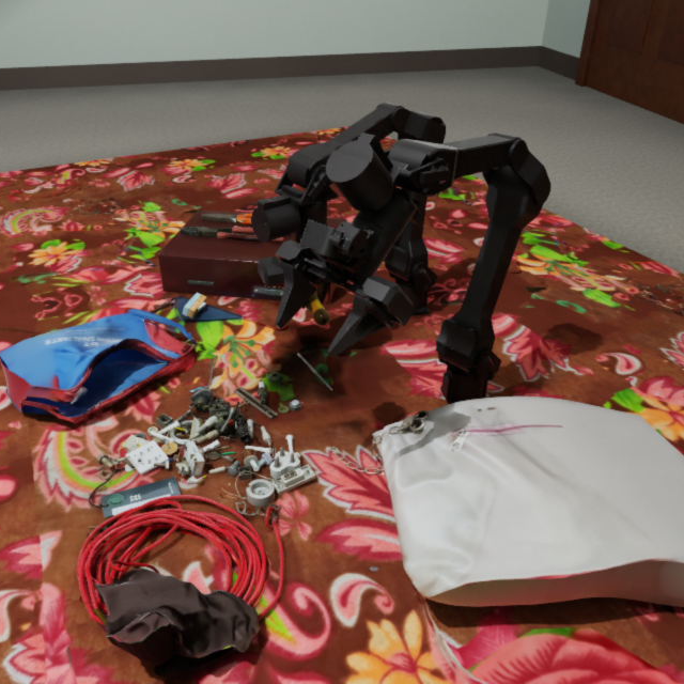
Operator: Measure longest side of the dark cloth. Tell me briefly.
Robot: The longest visible dimension of the dark cloth is 15.6 cm.
